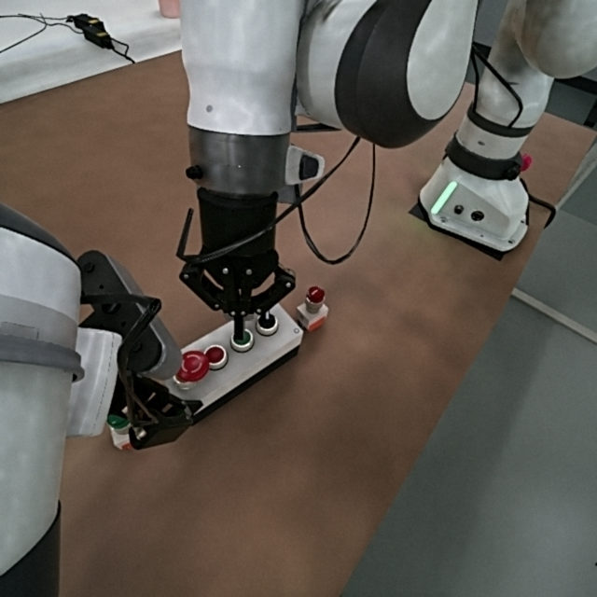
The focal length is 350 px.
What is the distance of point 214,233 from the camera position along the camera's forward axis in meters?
0.321

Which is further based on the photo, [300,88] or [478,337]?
[478,337]

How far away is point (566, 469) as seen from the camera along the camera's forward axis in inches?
45.45

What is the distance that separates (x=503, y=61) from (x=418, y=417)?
563 mm

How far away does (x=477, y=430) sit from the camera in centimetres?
120.6

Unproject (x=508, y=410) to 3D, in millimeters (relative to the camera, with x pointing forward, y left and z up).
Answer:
(1258, -761, -407)

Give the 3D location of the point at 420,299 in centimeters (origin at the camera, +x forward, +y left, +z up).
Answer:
(59.9, -21.0, -0.2)

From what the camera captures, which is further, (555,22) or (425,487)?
(425,487)

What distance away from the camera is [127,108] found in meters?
0.884

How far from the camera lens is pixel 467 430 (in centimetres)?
120.3

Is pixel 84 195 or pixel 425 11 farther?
pixel 84 195

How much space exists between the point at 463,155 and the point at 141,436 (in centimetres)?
65.6

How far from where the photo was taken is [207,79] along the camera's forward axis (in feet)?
0.827

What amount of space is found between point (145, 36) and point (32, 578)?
149.4cm

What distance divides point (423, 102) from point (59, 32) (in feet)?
4.731

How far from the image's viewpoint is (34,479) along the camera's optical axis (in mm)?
120

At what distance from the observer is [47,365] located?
126 mm
